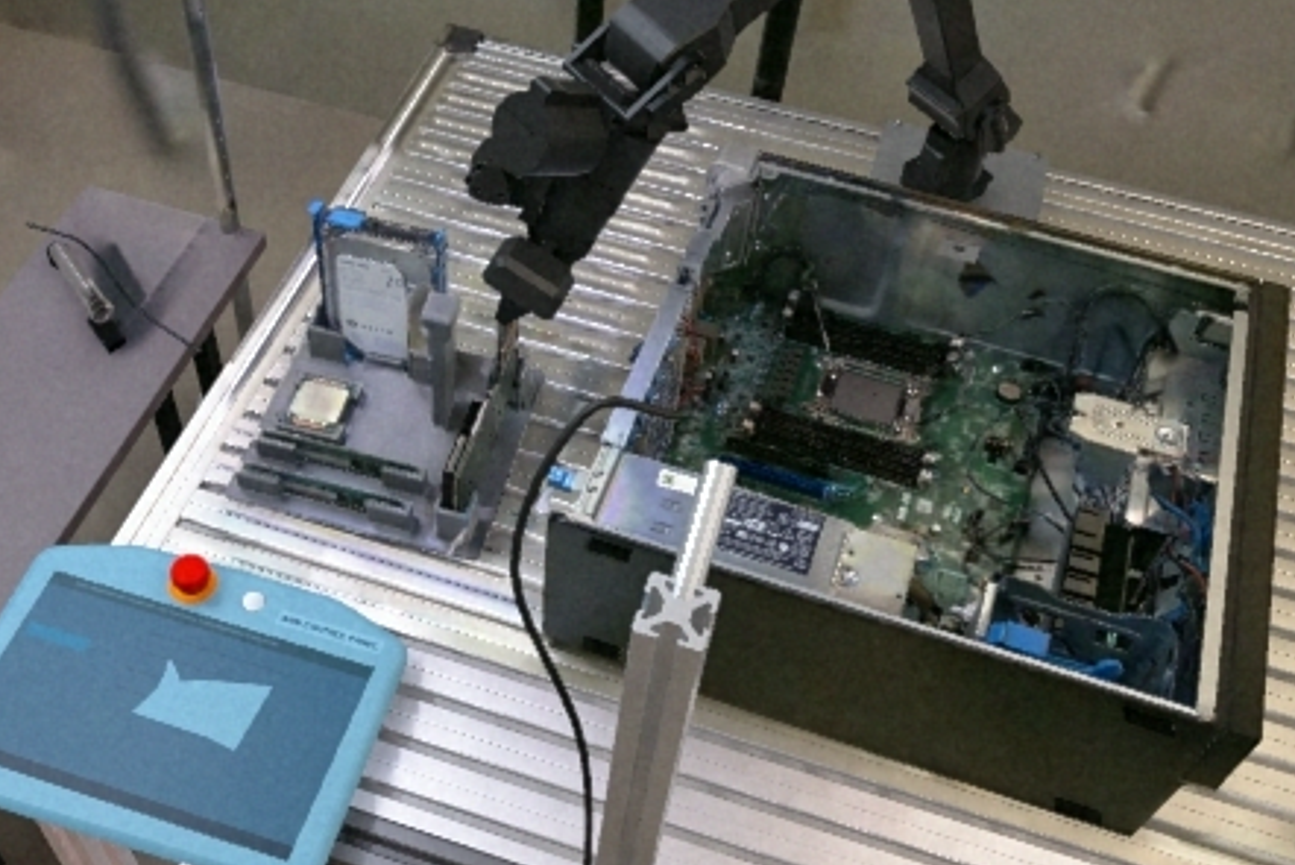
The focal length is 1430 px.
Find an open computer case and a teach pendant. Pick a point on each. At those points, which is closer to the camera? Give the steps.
Open computer case: pixel (859, 444), depth: about 118.9 cm
Teach pendant: pixel (159, 643), depth: about 104.9 cm
Compare the depths: 104.9 < 118.9
Answer: teach pendant
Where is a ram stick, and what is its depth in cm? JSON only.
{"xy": [358, 458], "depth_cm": 116.3}
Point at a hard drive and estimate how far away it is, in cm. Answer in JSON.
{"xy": [379, 274], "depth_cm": 116.4}
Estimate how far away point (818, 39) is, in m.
2.089
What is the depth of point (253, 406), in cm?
123.0
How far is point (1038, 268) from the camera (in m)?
1.181
